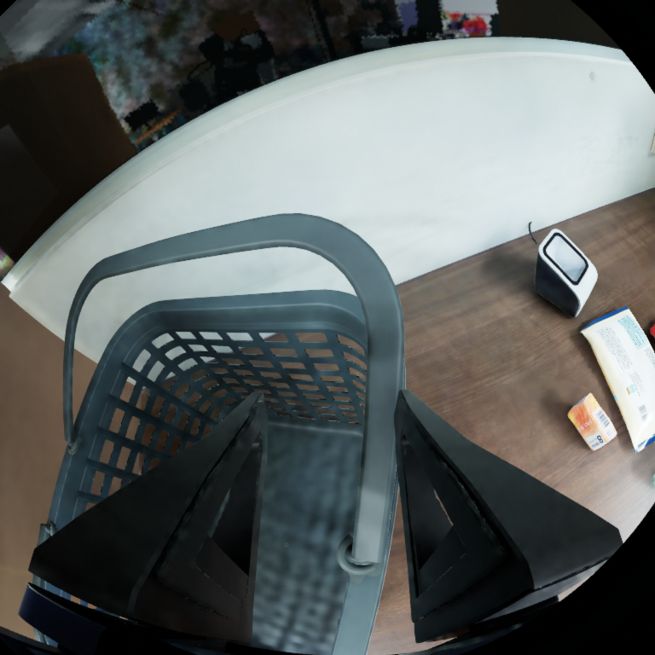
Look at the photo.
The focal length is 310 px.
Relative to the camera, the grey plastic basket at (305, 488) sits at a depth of 38 cm.
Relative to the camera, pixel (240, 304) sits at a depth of 24 cm.
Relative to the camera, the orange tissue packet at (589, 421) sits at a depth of 29 cm.
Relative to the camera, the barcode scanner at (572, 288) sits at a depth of 37 cm.
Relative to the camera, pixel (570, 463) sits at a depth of 30 cm.
